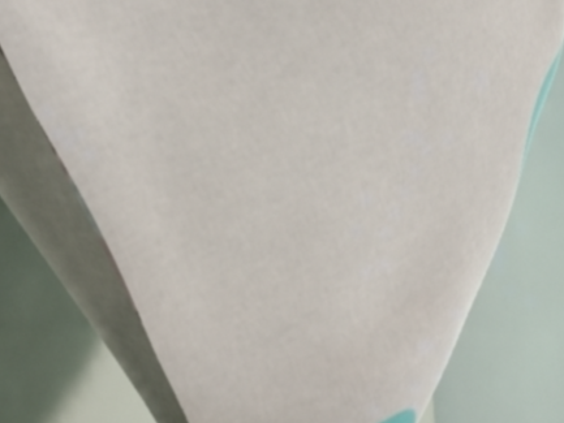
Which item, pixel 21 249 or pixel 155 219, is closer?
pixel 155 219

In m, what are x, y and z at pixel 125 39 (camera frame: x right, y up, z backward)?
(-0.025, 0.028, -0.129)

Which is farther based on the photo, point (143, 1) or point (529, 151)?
point (529, 151)

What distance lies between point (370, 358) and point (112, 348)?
4.8 cm

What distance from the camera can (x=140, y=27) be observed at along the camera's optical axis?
130 millimetres

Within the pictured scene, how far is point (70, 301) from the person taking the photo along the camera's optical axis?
0.916 ft

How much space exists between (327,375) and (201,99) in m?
0.05

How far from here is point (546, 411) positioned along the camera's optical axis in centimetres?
89.4

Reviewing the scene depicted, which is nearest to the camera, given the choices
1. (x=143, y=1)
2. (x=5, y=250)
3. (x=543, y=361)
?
(x=143, y=1)

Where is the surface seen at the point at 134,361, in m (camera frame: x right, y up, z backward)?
(-0.026, -0.026, -0.140)

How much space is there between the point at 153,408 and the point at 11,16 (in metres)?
0.07

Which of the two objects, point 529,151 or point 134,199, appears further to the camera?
point 529,151

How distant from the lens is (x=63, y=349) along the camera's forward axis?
27.2 cm

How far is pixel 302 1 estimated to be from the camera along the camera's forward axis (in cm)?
14.0

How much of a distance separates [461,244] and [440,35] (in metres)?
0.04

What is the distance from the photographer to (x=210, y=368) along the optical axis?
13.8 centimetres

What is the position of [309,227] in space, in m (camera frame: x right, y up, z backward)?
(0.005, -0.003, -0.143)

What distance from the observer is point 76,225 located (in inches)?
5.07

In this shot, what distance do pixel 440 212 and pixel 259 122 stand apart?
0.04m

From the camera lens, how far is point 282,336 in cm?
14.3

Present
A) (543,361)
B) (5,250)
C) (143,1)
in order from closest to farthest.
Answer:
(143,1) < (5,250) < (543,361)

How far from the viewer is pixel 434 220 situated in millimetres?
160

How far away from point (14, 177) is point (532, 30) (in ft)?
0.37
